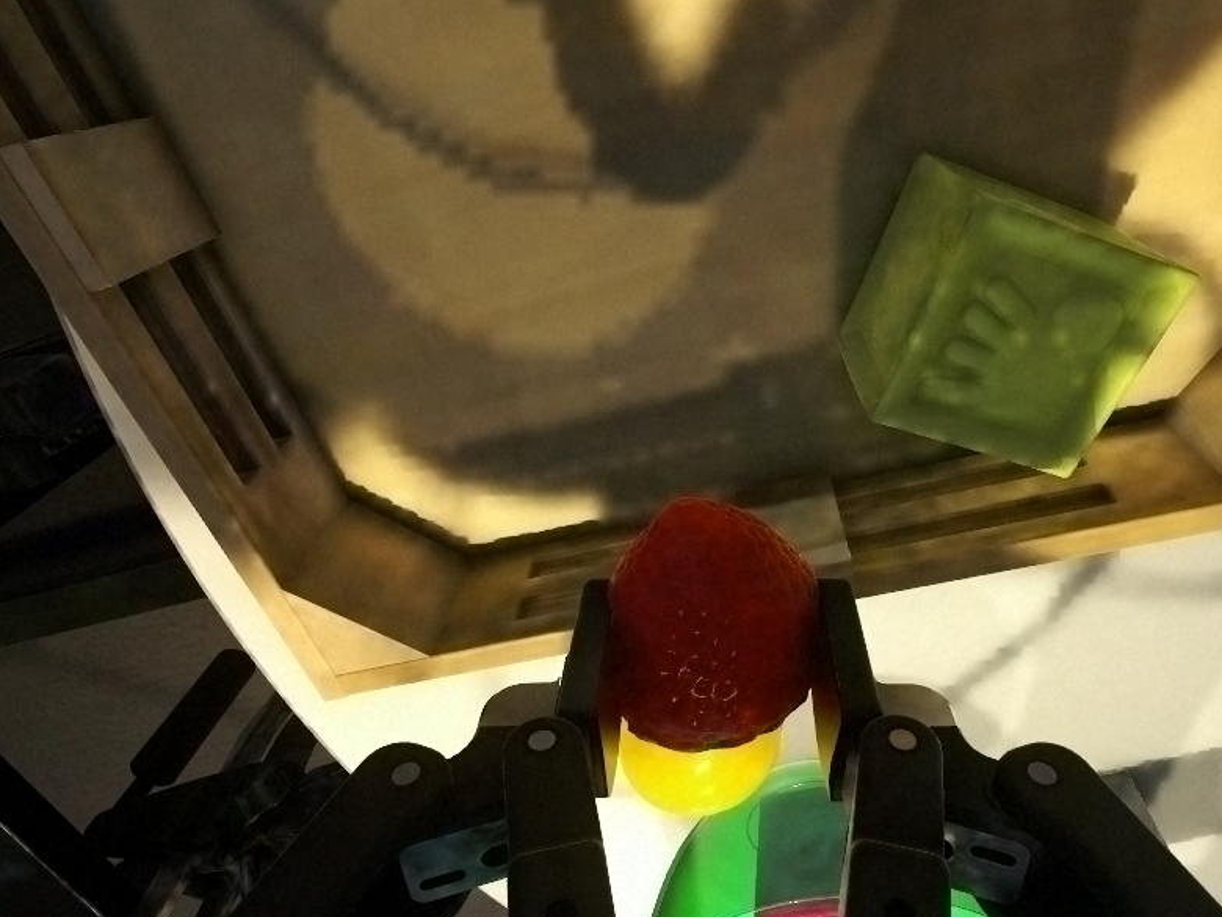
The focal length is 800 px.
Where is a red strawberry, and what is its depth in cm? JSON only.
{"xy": [672, 602], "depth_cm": 14.1}
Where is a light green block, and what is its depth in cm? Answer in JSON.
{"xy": [1017, 300], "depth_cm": 17.5}
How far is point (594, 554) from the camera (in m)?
0.26
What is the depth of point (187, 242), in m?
0.20
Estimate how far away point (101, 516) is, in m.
1.15
